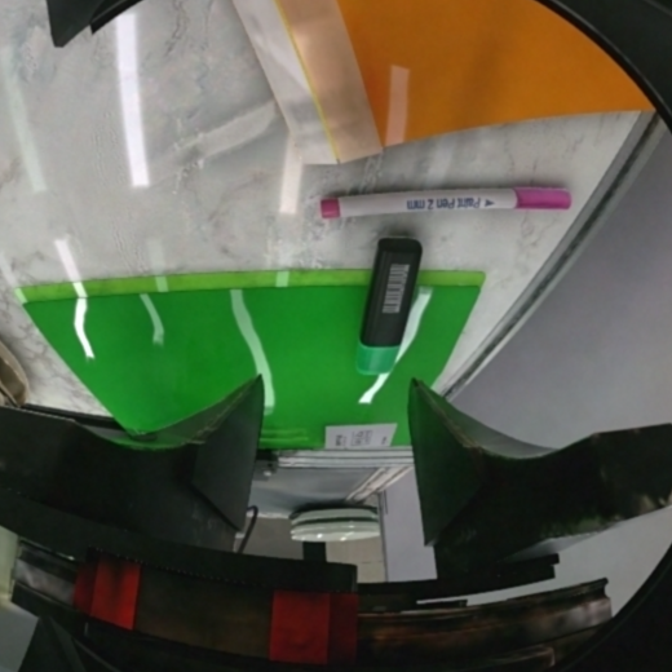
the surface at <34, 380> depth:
29.1 cm.
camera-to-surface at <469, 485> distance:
7.8 cm.
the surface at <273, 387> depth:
29.3 cm.
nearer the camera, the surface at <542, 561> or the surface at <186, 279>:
The surface at <542, 561>.
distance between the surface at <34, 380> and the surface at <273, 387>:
25.6 cm.
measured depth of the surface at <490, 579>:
6.8 cm.
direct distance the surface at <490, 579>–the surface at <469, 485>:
2.4 cm.
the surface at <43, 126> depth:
11.2 cm.
